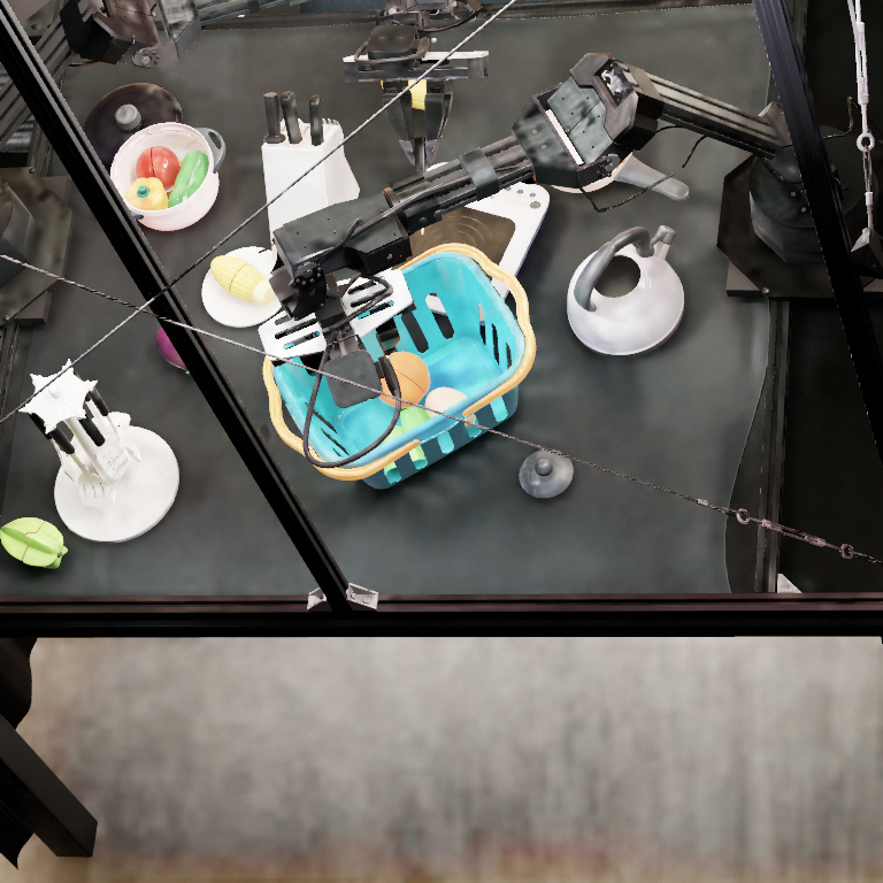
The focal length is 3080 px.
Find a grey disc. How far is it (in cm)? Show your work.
Pixel: (540, 478)
Endpoints: (520, 467), (570, 483)
Size in the image = sqrt((570 - 520)**2 + (483 - 467)**2) = 52 px
Actual size ~ 5.6 cm
Depth = focal length * actual size / size in the image = 3080 * 5.6 / 52 = 331.7 cm
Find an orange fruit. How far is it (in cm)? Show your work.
Pixel: (419, 369)
Endpoints: (394, 353), (429, 382)
Size in the image = sqrt((429 - 394)**2 + (382 - 353)**2) = 45 px
Actual size ~ 4.8 cm
Depth = focal length * actual size / size in the image = 3080 * 4.8 / 45 = 328.5 cm
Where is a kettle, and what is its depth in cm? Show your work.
Pixel: (624, 300)
Endpoints: (567, 301), (681, 285)
Size in the image = sqrt((681 - 567)**2 + (301 - 285)**2) = 115 px
Actual size ~ 12.1 cm
Depth = focal length * actual size / size in the image = 3080 * 12.1 / 115 = 324.1 cm
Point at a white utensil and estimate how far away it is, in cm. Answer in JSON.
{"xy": [117, 466], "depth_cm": 320.0}
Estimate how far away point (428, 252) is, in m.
3.189
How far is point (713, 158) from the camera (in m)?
3.313
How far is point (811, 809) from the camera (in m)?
3.753
